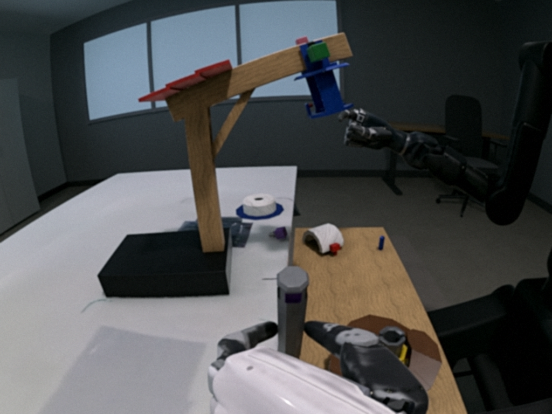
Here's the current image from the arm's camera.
The curved white cover at [328, 237] and the stand at [153, 259] are 0.37 m apart.
The stand at [153, 259] has a depth from the camera of 0.38 m.
Along the optical axis, the white faceted ring at [252, 206] is offset behind the green block at [323, 48] by 0.32 m.
Measured point to point, the surface at [145, 260] and the white faceted ring at [252, 206] are 0.27 m apart.
Out of the dark grey octagonal rod at [297, 292] and the bracket at [320, 89], closest to the camera is the dark grey octagonal rod.
The distance between the lens and the surface at [149, 291] is 0.35 m.
Measured from the camera, the curved white cover at [328, 237] is 0.61 m away.
